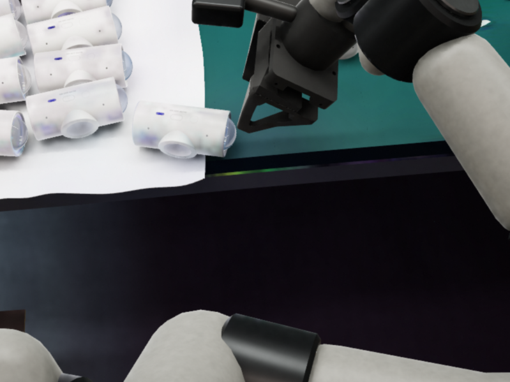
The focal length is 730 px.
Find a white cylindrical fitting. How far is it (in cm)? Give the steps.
Pixel: (184, 137)
Endpoints: (132, 125), (235, 138)
Size in the image = sqrt((235 - 132)^2 + (138 - 125)^2) = 104 px
Real size ≈ 10.6 cm
Depth = focal length * real size / size in the image = 730 * 10.6 / 104 = 74.4 cm
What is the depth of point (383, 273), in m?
1.501
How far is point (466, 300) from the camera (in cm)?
146.1
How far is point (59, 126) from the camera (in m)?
0.764
